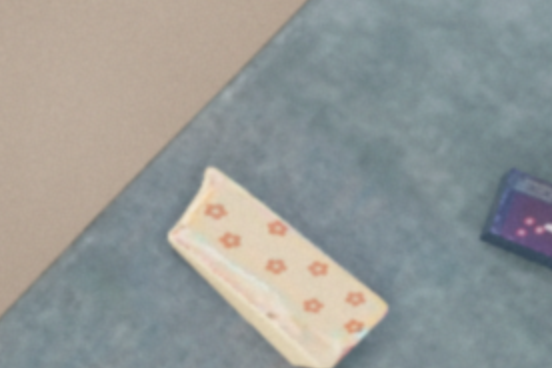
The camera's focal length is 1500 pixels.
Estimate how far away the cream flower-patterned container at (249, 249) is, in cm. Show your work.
Real size ≈ 15.4 cm
Edge pixels: (186, 210), (355, 345)
Apparent size = √((355 − 186)² + (345 − 210)²) = 216 px
Depth = focal length × real size / apparent size = 1500 × 15.4 / 216 = 106.9 cm
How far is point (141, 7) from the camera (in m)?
1.876
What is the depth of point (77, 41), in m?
1.861
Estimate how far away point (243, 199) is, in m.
1.069
